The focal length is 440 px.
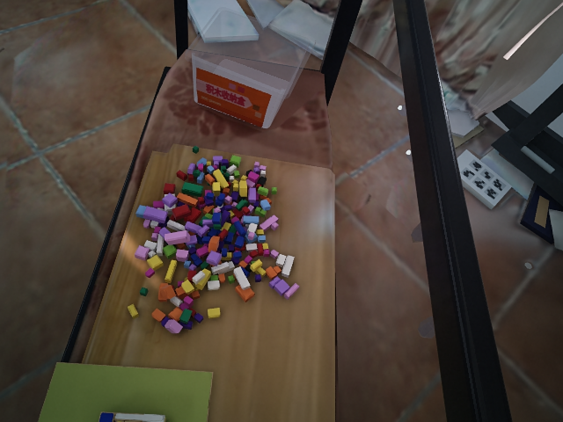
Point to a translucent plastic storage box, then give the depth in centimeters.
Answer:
[236, 80], 77.1 centimeters

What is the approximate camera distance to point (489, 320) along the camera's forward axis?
23.2cm

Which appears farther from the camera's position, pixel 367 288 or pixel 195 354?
pixel 367 288

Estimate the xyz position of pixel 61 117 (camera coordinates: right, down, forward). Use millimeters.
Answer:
(-699, -298, 1410)

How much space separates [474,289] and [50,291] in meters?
1.094

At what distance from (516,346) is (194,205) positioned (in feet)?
3.229

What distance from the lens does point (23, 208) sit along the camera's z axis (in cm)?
120.8

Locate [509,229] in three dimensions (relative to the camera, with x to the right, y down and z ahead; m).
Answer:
(0.738, 0.058, 1.402)

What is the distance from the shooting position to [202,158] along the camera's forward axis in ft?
2.435

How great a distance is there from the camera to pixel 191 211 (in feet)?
2.254

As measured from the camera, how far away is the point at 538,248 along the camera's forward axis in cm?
137.4

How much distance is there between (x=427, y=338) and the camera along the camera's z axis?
45.30 inches

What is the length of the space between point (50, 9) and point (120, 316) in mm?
1595

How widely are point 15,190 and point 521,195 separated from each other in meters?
1.585

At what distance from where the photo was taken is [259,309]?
2.047ft

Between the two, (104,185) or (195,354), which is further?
(104,185)

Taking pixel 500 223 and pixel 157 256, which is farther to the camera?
pixel 500 223

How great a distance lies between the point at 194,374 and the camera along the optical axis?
0.559 m
